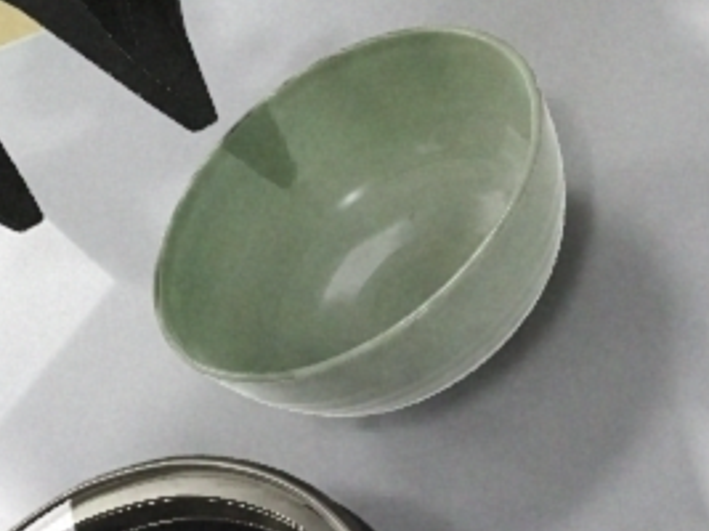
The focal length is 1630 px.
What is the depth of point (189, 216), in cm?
52.2
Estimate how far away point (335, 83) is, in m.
0.53
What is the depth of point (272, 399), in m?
0.46
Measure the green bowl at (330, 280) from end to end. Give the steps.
Physical size ≈ 12.8 cm
Opposite edges: (220, 383), (532, 71)
Size in the image = sqrt((532 - 220)^2 + (383 - 71)^2) = 441 px
